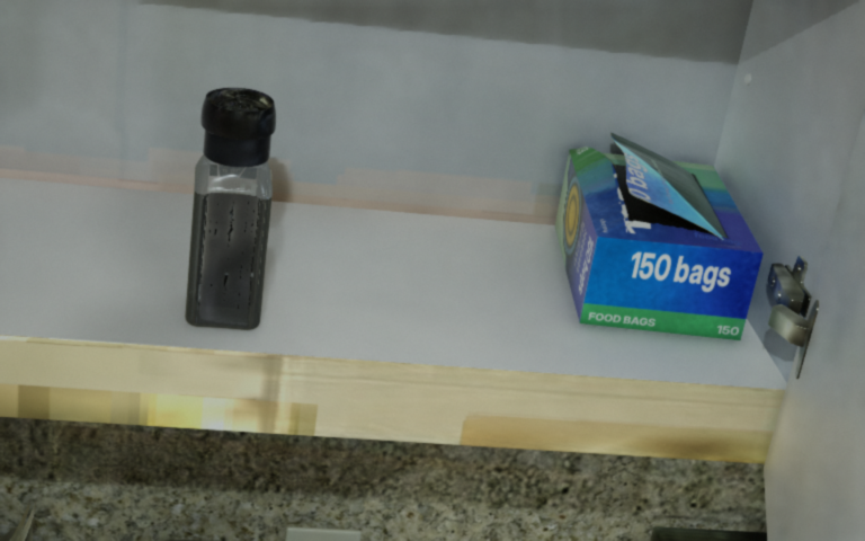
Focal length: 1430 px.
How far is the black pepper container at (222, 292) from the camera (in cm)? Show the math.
True span ≈ 5.4 cm
Edge pixels: (190, 240), (266, 245)
Apparent span = √((266 - 190)² + (245 - 240)²) = 76 px
Depth = focal length · true span / apparent span = 1430 · 5.4 / 76 = 101.6 cm
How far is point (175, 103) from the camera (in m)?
1.228
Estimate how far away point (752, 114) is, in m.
1.218
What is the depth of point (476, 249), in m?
1.244
